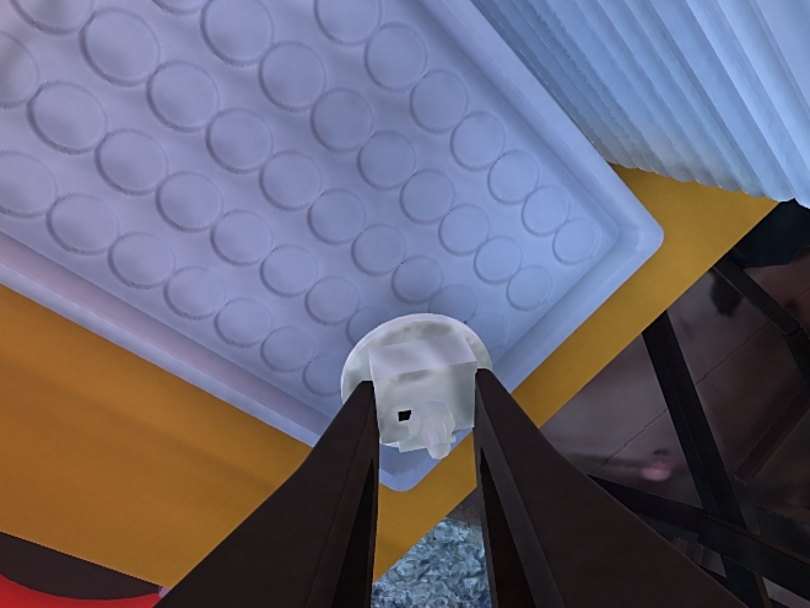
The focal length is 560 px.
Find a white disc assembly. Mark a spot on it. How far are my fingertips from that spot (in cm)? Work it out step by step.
Where the fingertips would meet: at (425, 398), depth ≈ 11.4 cm
White disc assembly: at (395, 353), depth ≈ 10.8 cm
Ahead = object depth - fingertip depth = 10.8 - 11.4 = -0.6 cm
Right of the fingertips ≈ -0.6 cm
Down from the fingertips ≈ -1.0 cm
Total distance = sqrt(ahead^2 + right^2 + down^2) = sqrt((-0.6)^2 + (-0.6)^2 + (-1.0)^2) = 1.3 cm
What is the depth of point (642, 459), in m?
1.025
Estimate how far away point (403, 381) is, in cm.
10.3
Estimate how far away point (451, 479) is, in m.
0.188
